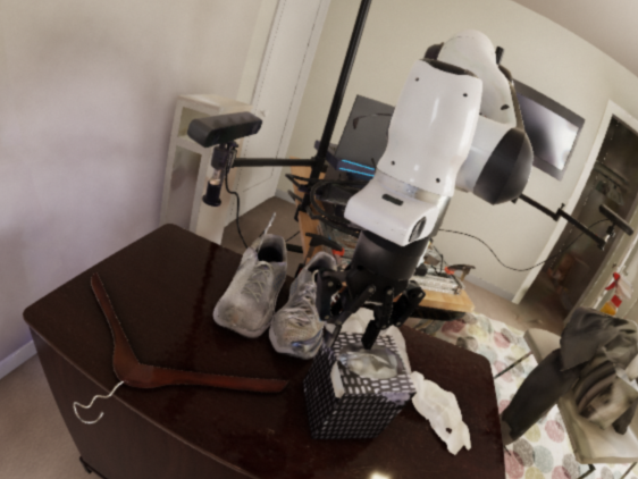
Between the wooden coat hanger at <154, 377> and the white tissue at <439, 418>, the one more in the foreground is the wooden coat hanger.
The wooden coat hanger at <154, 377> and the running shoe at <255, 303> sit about 23.5 centimeters from each other.
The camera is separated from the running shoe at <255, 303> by 61.5 centimeters.
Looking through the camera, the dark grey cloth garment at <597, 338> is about 58.8 centimeters away.
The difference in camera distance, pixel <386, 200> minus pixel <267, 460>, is -9.3 centimeters.
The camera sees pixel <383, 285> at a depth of 38.9 centimeters.
